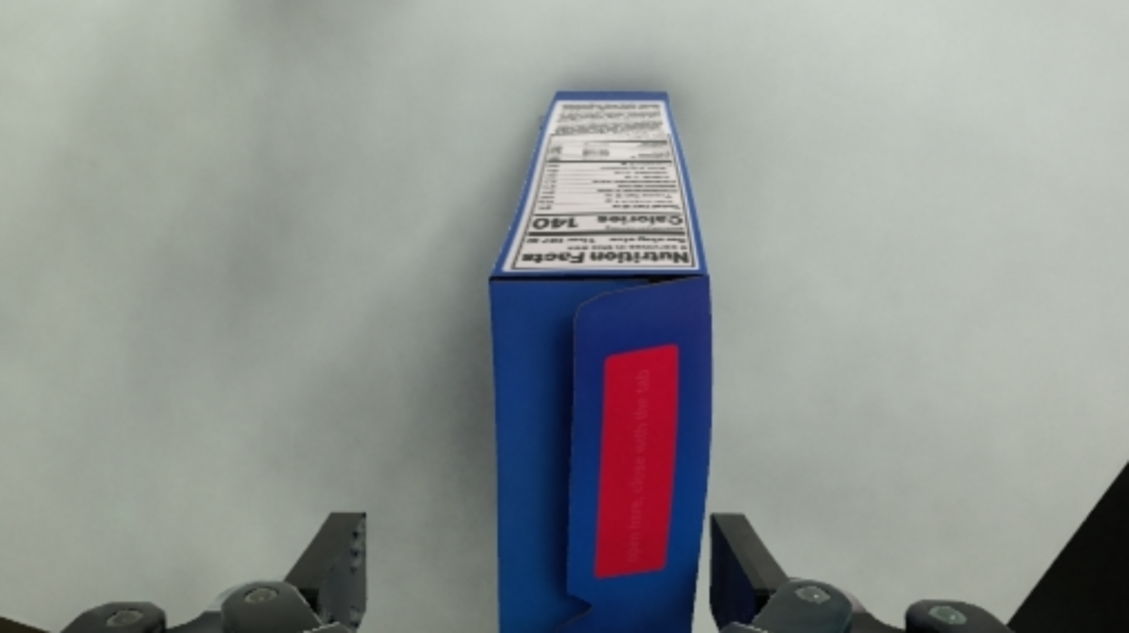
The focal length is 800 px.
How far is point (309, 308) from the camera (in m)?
0.320
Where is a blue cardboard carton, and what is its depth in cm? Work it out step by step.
Location: (576, 567)
Opposite edges: (495, 397), (711, 397)
Apparent size = 711 − 495 = 216 px
Physical size ≈ 4.0 cm
Depth = focal length × physical size ÷ apparent size = 800 × 4.0 ÷ 216 = 14.8 cm
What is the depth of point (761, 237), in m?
0.287
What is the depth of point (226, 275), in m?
0.318
